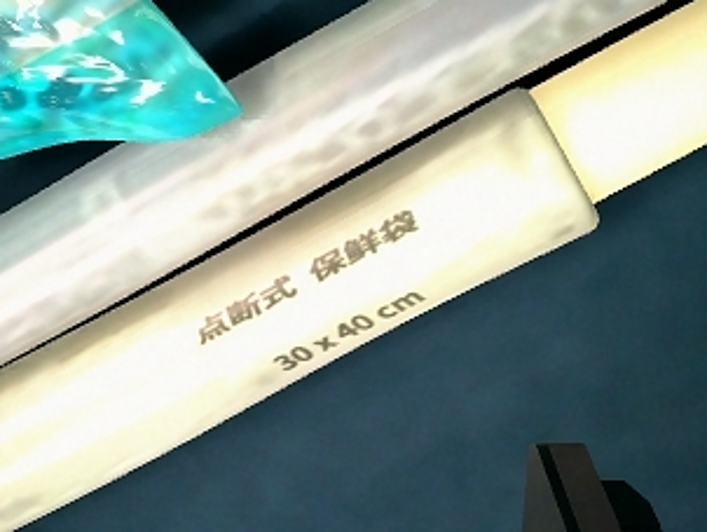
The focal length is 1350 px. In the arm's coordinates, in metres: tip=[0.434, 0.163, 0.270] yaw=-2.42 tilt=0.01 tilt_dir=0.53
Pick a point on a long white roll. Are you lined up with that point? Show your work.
Long white roll: pixel (427, 209)
Going straight down, the gripper lands at: (247, 118)
Gap right in the picture ~ 0.048 m
Gap up in the picture ~ -0.025 m
Picture right, in the arm's axes = (cos(yaw), sin(yaw)) = (cos(-2.42), sin(-2.42)) = (-0.751, -0.661)
Picture up, in the arm's axes = (-sin(yaw), cos(yaw)) = (0.661, -0.751)
Move = gap right * picture right + gap up * picture up = 0.048 * (-0.751, -0.661) + (-0.025) * (0.661, -0.751) = (-0.053, -0.013) m
Goal = tip + move = (0.434, 0.163) + (-0.053, -0.013) = (0.381, 0.150) m
Distance to move = sqrt((-0.053)**2 + (-0.013)**2) = 0.055 m
Lined up (within 0.02 m)? 0.055 >= 0.02, so no
